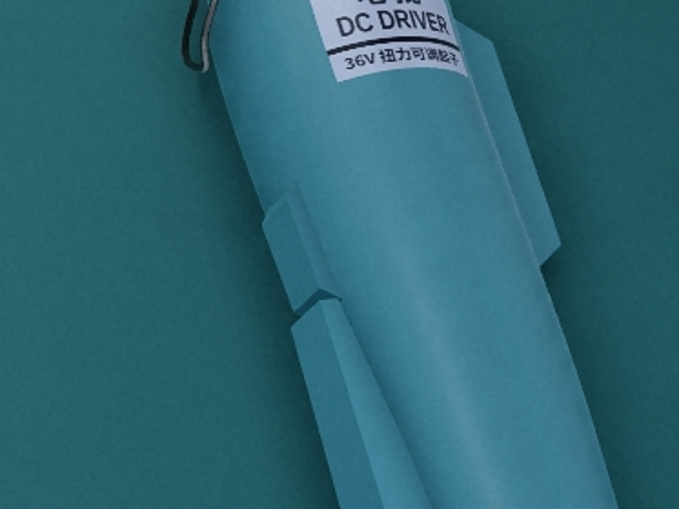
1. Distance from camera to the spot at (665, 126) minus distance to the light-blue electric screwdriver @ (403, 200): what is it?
Roughly 5.7 cm farther from the camera.
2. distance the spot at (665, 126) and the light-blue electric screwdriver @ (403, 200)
It comes to 7.3 cm.
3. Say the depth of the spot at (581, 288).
37.5 cm from the camera.
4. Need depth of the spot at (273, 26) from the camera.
It's about 34.7 cm away.
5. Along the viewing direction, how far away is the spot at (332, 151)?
Close to 33.9 cm.
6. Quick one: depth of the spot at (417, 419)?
Maybe 32.8 cm.
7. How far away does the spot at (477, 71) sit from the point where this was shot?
Its depth is about 36.4 cm.
